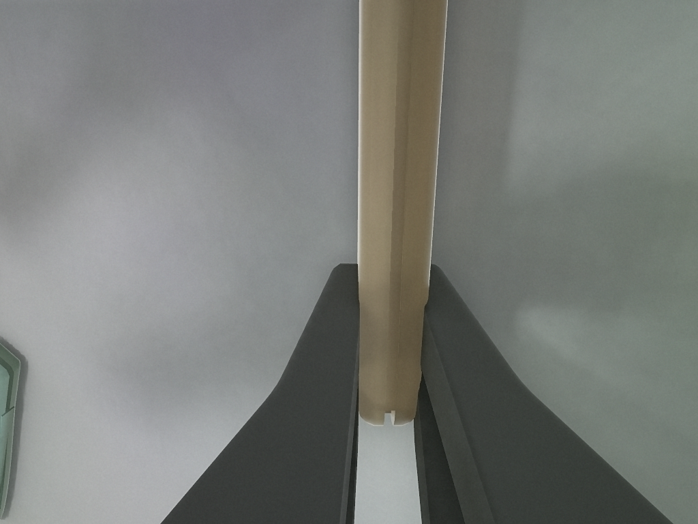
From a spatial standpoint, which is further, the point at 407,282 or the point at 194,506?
the point at 407,282

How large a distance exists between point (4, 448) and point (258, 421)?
0.17 meters

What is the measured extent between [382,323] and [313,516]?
39 millimetres

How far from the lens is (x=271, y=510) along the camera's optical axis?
0.204 ft

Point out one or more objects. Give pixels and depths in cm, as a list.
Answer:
- tan folding knife (402,150): 8.6 cm

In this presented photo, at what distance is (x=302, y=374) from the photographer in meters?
0.08

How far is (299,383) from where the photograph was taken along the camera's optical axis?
80 mm

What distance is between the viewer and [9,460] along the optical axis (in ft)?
0.75

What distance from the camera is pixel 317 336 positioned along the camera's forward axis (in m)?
0.09

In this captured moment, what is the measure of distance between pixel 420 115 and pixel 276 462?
0.125ft

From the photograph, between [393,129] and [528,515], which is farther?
[393,129]

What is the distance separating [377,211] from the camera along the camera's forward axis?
8.9cm

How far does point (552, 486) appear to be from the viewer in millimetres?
65

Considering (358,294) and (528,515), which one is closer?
(528,515)

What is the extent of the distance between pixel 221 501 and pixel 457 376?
29 millimetres

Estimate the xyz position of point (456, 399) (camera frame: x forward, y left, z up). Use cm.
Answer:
(7.8, -1.0, -1.3)

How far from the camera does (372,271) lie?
9.4 centimetres

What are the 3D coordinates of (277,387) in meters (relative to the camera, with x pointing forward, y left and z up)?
(0.080, 0.007, -0.013)
